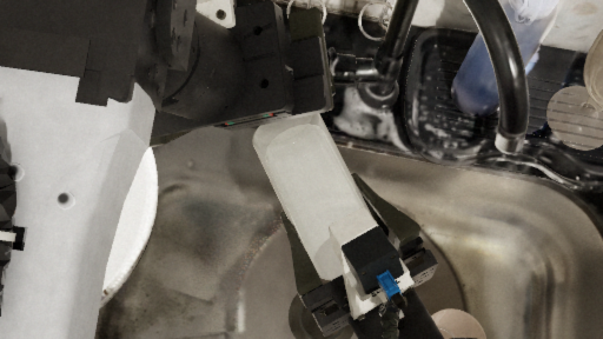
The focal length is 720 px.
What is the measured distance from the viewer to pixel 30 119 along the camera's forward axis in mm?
235

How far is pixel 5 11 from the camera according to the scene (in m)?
0.239

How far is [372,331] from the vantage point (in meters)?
0.531

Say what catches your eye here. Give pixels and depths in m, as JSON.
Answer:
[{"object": "tap spout", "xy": [509, 85], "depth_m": 0.493}, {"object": "black tap", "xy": [380, 93], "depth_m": 0.783}]

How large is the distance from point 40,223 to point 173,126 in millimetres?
197

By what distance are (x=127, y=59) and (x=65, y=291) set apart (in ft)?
0.256

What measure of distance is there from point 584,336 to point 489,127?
0.252m

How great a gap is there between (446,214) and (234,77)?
573 millimetres

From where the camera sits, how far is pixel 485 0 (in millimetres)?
488

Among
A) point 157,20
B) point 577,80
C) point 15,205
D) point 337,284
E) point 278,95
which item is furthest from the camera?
point 577,80

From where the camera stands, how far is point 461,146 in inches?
31.01

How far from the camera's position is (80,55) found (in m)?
0.237

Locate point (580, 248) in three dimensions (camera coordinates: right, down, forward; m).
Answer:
(0.319, 0.091, 0.827)

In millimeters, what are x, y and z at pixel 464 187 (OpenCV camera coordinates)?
(190, 21, 842)

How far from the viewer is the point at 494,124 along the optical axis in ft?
2.625

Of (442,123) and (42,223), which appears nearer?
(42,223)

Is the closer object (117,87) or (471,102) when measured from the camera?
(117,87)

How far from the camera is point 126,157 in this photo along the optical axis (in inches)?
10.00
